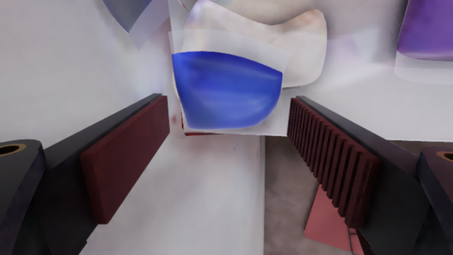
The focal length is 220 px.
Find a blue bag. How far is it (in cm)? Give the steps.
Position in the image: (201, 60)
Opposite edges: (175, 79), (282, 79)
Apparent size = 282 - 175 = 107 px
True size ≈ 5.3 cm
Depth = focal length * true size / apparent size = 220 * 5.3 / 107 = 10.9 cm
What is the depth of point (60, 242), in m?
0.047
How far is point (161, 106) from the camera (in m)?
0.108
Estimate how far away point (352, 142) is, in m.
0.063
